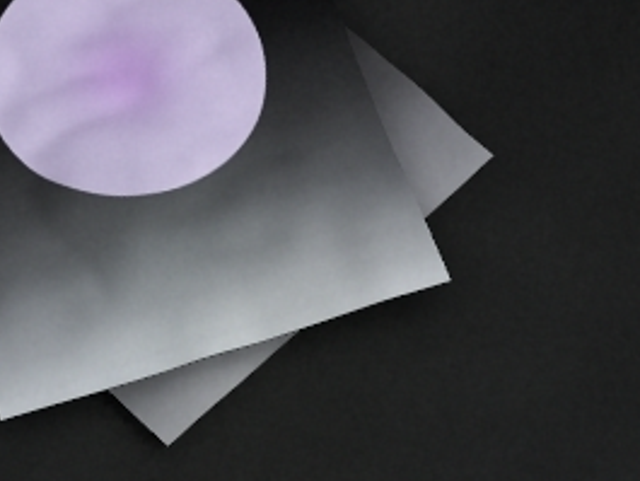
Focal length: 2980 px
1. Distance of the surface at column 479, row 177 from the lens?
841 mm
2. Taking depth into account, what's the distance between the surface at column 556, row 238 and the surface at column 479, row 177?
28 mm
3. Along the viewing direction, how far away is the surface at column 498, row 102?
853 mm
